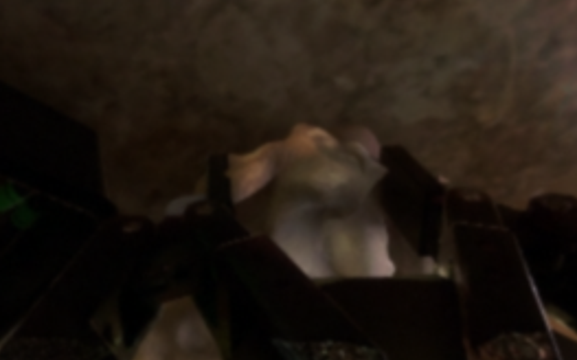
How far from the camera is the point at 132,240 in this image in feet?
0.338

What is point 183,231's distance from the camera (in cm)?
11.7

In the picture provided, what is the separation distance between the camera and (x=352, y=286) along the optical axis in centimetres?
9.7

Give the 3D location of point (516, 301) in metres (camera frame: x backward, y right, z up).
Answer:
(-0.085, 0.036, -0.019)

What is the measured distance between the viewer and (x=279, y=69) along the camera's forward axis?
18.8 centimetres

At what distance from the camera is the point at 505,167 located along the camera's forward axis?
273 mm

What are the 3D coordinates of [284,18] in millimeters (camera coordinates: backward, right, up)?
(-172, -4, 63)

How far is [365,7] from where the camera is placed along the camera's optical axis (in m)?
0.177

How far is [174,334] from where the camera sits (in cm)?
15.8

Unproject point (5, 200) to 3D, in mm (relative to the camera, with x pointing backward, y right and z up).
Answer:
(-183, -124, -9)

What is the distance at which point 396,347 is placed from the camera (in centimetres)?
8.3

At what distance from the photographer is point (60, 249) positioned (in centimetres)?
17.3
